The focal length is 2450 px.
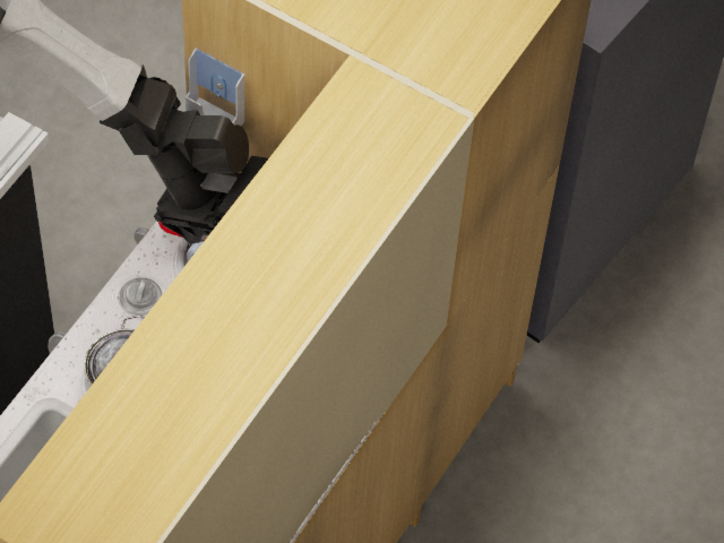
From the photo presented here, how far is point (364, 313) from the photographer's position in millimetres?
2690

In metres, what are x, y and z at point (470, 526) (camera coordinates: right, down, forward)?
(0.159, 0.376, 3.612)

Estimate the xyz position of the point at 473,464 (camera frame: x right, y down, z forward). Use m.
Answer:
(0.166, 0.288, 3.664)

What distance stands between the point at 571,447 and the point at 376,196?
1.144m

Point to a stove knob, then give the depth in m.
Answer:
(138, 287), 3.066 m

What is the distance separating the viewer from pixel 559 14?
9.208 feet

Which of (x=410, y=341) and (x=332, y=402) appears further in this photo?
(x=410, y=341)

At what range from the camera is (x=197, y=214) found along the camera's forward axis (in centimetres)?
297.6

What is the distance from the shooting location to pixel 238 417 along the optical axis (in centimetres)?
249.3

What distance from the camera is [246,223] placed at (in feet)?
8.572

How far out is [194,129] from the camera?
288.9 cm

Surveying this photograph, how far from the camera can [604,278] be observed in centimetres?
383.9

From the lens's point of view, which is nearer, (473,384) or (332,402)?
(332,402)

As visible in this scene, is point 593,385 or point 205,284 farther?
point 593,385

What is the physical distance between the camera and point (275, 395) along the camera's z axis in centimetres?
252.4

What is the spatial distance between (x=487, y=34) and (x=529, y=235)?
22.57 inches

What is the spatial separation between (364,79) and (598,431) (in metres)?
1.142

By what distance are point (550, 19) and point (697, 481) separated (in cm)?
110.5
